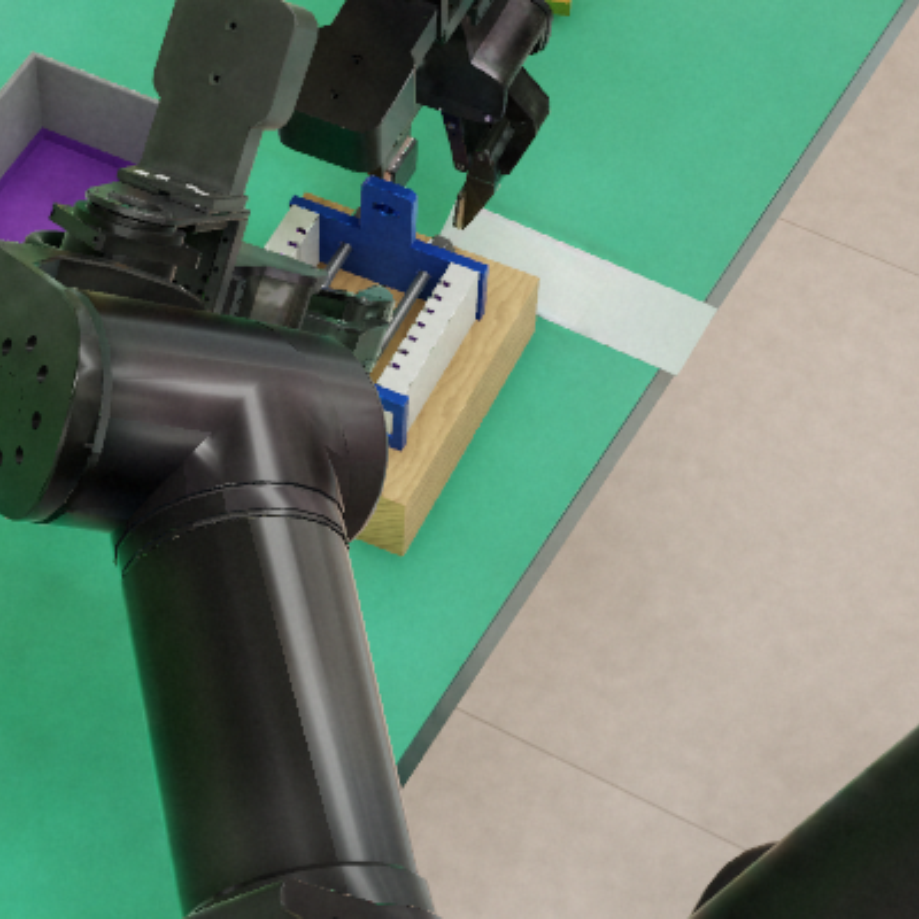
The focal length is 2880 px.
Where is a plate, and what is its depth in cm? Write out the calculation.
Pixel: (377, 235)
Edge pixels: (292, 198), (488, 271)
Size in pixels = √((488 - 292)² + (271 - 198)²) = 209 px
Actual size ≈ 10.0 cm
Depth = focal length × actual size / size in pixels = 2880 × 10.0 / 209 = 137.8 cm
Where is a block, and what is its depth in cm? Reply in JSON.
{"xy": [456, 428], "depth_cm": 131.9}
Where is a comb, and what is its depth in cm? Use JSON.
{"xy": [439, 322], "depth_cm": 130.3}
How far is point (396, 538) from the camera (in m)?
1.31
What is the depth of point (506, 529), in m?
1.32
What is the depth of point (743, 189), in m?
1.45
